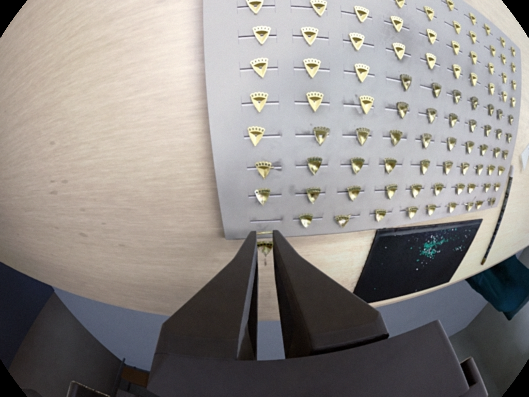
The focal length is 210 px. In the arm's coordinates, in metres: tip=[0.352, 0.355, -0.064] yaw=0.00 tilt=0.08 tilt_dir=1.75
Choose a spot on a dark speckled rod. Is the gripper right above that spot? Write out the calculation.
Dark speckled rod: at (487, 252)
Where the gripper would land: (263, 215)
Gap right in the picture ~ 0.344 m
Gap up in the picture ~ -0.101 m
Picture right, in the arm's axes = (cos(yaw), sin(yaw)) = (cos(0.00), sin(0.00)) = (1.000, 0.000)
Picture up, in the arm's axes = (-sin(yaw), cos(yaw)) = (0.000, 1.000)
Move = gap right * picture right + gap up * picture up = 0.344 * (1.000, 0.000) + (-0.101) * (0.000, 1.000) = (0.344, -0.101) m
New position = tip + move = (0.352, 0.355) + (0.344, -0.101) = (0.696, 0.254) m
Length of the move = sqrt(0.344**2 + (-0.101)**2) = 0.359 m
Lined up (within 0.02 m)? 0.359 >= 0.02, so no
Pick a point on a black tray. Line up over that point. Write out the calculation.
Black tray: at (398, 257)
Where the gripper would land: (263, 215)
Gap right in the picture ~ 0.130 m
Gap up in the picture ~ -0.064 m
Picture right, in the arm's axes = (cos(yaw), sin(yaw)) = (cos(0.00), sin(0.00)) = (1.000, 0.000)
Picture up, in the arm's axes = (-sin(yaw), cos(yaw)) = (0.000, 1.000)
Move = gap right * picture right + gap up * picture up = 0.130 * (1.000, 0.000) + (-0.064) * (0.000, 1.000) = (0.130, -0.064) m
New position = tip + move = (0.352, 0.355) + (0.130, -0.064) = (0.482, 0.291) m
Length of the move = sqrt(0.130**2 + (-0.064)**2) = 0.145 m
Lined up already (within 0.02 m)? 0.145 >= 0.02, so no
